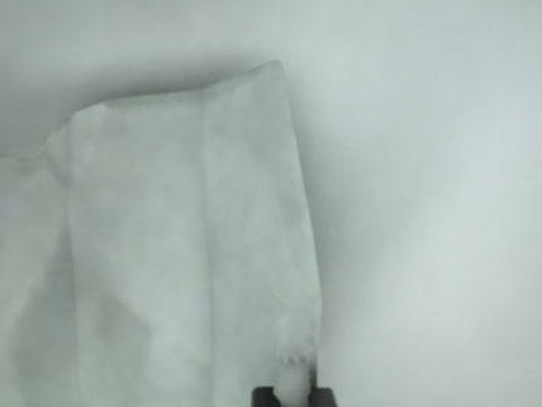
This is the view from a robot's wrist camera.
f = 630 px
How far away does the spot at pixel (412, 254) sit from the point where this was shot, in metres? around 0.210 m
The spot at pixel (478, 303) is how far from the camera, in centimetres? around 21.1 cm
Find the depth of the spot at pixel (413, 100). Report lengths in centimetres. around 20.7 cm
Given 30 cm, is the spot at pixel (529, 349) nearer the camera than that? yes
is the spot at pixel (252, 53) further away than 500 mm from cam no
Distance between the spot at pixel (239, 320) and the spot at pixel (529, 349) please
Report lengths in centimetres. around 10.2 cm
